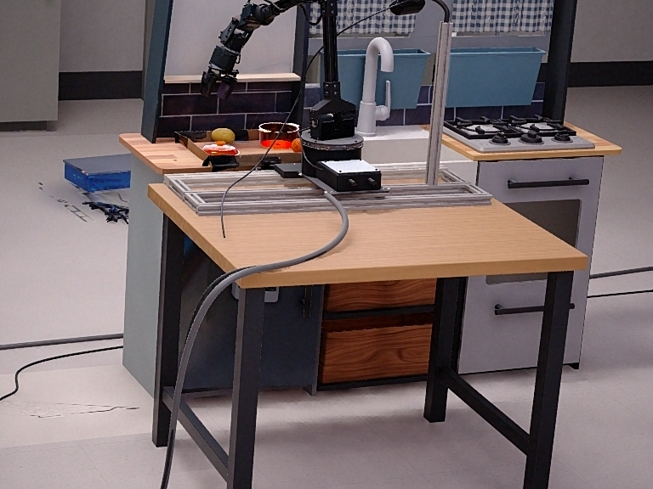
Find the depth of the tap spout located at x=371, y=83. Round it. Answer: 4.0m.
what is distance between the tap spout located at x=371, y=83 and the spot at x=104, y=311
Round it. Answer: 0.9m.
How far are the spot at x=65, y=373 and the spot at x=247, y=119 from each other? Round it. Answer: 0.7m.
Who's closer to the camera, the spot at x=99, y=168 or the spot at x=247, y=119? Answer: The spot at x=247, y=119.
How far off is the spot at x=195, y=116 from whoever took this picture? Round it. Answer: 3.9m.
How far away from the viewer does the spot at x=104, y=311 sit? Round it. Answer: 4.4m.
